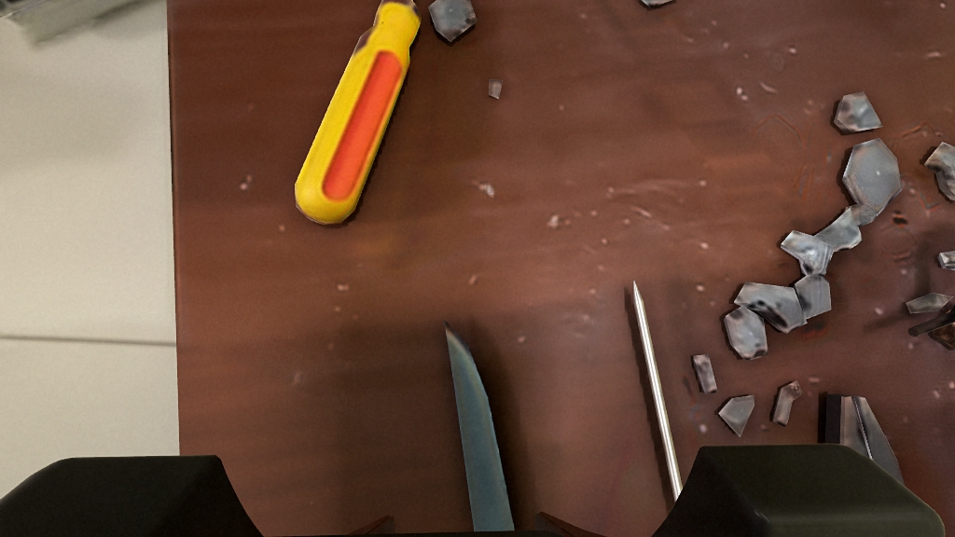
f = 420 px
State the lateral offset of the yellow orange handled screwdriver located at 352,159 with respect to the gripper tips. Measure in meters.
Left by 0.053 meters
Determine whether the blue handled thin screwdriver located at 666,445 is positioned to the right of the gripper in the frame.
Yes
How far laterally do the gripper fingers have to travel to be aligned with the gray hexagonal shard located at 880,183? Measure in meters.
Right by 0.225 meters
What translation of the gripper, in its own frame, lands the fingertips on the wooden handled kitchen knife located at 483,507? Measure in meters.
Right by 0.008 meters, down by 0.034 meters and forward by 0.037 meters
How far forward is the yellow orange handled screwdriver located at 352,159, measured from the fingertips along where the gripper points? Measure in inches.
3.9 inches
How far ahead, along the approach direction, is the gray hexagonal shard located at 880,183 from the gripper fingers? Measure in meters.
0.112 meters
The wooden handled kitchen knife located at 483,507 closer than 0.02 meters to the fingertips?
No
